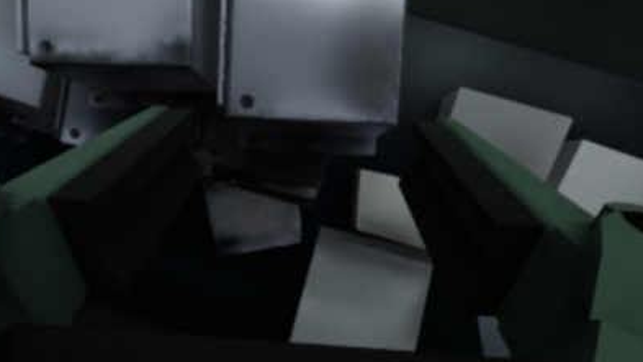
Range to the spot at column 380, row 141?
25.4 cm

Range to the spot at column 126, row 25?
9.1 cm

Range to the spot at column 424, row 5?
26.4 cm

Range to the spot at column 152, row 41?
9.1 cm

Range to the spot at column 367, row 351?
2.9 cm

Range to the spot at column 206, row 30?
10.5 cm

